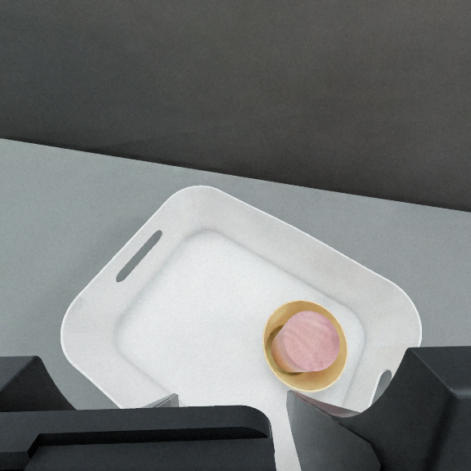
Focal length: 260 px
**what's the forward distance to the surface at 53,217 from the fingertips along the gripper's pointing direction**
I'd say 26.6 centimetres.

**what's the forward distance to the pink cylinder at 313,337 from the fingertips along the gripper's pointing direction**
I'd say 6.0 centimetres.

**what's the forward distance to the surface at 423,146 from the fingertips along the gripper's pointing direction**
I'd say 26.3 centimetres.

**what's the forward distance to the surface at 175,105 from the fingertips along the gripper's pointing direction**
I'd say 30.0 centimetres.

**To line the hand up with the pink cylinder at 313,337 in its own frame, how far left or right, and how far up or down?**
To center the pink cylinder at 313,337 on the tool axis, the gripper moves 6.2 centimetres right and 1.2 centimetres down.

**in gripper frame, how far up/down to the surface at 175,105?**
The up/down move of the end effector in its own frame that lines it up with the surface at 175,105 is 18.4 centimetres up.

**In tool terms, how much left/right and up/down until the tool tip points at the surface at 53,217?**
Move the gripper 25.5 centimetres left and 3.5 centimetres up.

